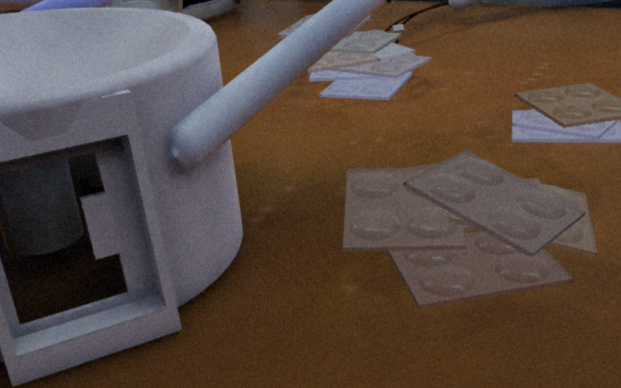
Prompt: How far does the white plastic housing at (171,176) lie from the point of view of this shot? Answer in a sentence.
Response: Its depth is about 6.6 in.

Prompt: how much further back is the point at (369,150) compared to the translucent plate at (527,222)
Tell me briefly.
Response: 3.2 in.

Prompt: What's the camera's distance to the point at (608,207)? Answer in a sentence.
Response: I'd say 8.1 in.

